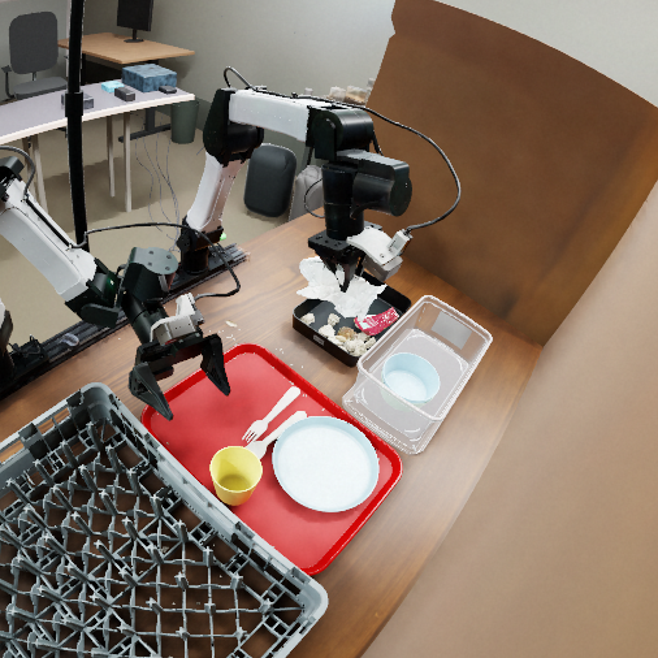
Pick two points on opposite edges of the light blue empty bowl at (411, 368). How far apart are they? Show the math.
Real span ≈ 12.1 cm
Edge pixels: (386, 360), (436, 393)
Span in pixels = √((436 - 386)² + (393 - 360)²) = 60 px
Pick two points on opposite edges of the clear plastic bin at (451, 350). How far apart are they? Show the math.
Real span ≈ 18.9 cm
Edge pixels: (379, 338), (460, 392)
Span in pixels = √((460 - 379)² + (392 - 338)²) = 97 px
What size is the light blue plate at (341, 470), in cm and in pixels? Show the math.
Real span ≈ 18.3 cm
Edge pixels: (273, 464), (378, 464)
Span in pixels = 378 - 273 = 105 px
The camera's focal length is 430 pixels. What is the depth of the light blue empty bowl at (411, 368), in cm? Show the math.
Depth = focal length × real span / span in pixels = 430 × 12.1 / 60 = 86.7 cm
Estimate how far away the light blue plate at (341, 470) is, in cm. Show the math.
Depth = focal length × real span / span in pixels = 430 × 18.3 / 105 = 74.9 cm
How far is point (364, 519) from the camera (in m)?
0.649
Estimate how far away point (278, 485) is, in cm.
68.1
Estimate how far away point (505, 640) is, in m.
0.245
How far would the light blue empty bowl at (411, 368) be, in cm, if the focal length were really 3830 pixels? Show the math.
Depth = focal length × real span / span in pixels = 3830 × 12.1 / 60 = 772.4 cm
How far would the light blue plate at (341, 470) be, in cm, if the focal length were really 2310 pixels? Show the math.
Depth = focal length × real span / span in pixels = 2310 × 18.3 / 105 = 402.6 cm
